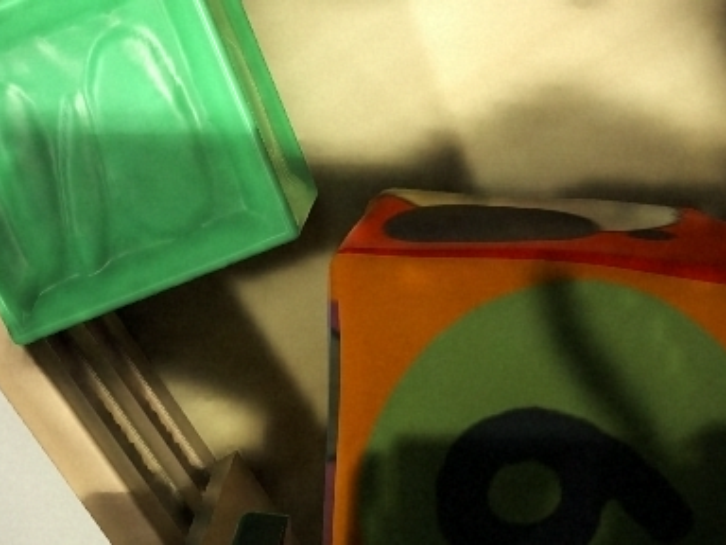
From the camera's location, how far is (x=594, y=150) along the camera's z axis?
0.783 feet

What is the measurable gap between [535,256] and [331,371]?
0.120 feet

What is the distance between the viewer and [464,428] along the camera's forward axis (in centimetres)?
17.0

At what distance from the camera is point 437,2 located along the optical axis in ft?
0.764

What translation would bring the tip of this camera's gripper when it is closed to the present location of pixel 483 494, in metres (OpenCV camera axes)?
(-0.014, -0.007, 0.004)

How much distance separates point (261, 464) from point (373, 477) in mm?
88

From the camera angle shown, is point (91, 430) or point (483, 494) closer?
point (483, 494)

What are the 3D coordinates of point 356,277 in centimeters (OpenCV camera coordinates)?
(-0.1, 0.1, 16.9)

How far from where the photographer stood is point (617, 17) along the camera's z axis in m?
0.233

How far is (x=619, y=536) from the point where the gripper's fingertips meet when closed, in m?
0.008

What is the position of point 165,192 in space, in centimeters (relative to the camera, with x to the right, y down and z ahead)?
(-3.4, -1.4, 19.3)

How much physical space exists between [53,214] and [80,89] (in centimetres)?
2.2

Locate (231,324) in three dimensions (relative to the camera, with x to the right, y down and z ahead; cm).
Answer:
(-2.9, 1.2, 24.9)

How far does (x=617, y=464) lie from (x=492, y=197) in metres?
0.080

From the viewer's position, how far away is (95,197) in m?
0.193

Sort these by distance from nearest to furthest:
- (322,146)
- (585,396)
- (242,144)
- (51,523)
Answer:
(585,396)
(242,144)
(322,146)
(51,523)

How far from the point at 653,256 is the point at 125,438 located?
0.368 feet

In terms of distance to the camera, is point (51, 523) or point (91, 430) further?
point (51, 523)

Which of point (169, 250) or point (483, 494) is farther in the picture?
point (169, 250)

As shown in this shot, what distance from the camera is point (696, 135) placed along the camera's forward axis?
0.779 ft

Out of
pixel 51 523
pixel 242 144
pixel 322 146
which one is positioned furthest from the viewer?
pixel 51 523

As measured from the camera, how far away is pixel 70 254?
196 mm

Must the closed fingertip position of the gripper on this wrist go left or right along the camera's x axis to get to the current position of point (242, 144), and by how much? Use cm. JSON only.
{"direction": "left", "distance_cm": 5.3}

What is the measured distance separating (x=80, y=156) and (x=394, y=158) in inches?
2.90

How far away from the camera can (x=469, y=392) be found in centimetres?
16.9

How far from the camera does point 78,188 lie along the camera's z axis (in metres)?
0.192
